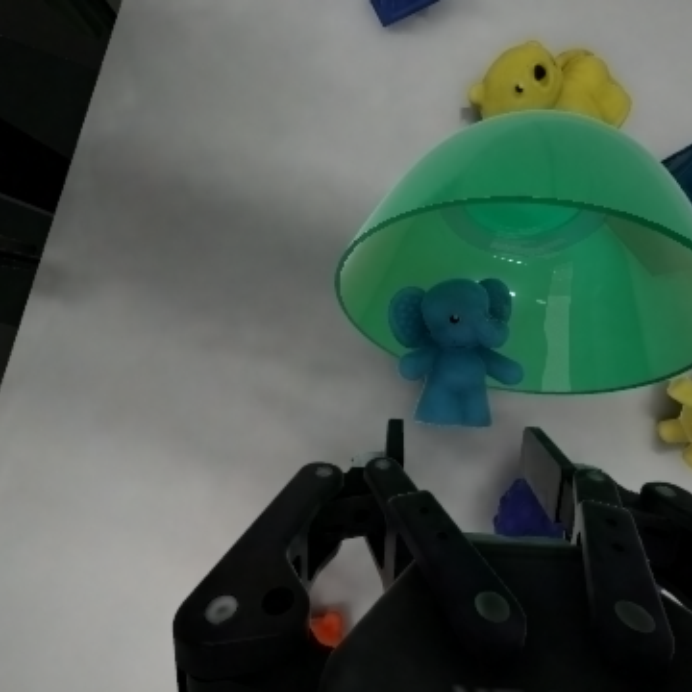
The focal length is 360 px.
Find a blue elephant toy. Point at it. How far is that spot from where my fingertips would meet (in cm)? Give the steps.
Where the fingertips would meet: at (462, 440), depth: about 16.6 cm
Blue elephant toy: at (456, 377), depth: about 19.6 cm
Forward = object depth - fingertip depth = 19.6 - 16.6 = 3.0 cm
Right of the fingertips: about 0.4 cm
Down from the fingertips: about -2.5 cm
Straight-line distance = sqrt(forward^2 + right^2 + down^2) = sqrt(3.0^2 + 0.4^2 + (-2.5)^2) = 3.9 cm
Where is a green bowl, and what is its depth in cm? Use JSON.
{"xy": [639, 293], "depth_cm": 17.3}
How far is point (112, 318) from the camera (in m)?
0.214
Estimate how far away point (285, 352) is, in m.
0.225
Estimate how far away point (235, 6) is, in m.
0.214
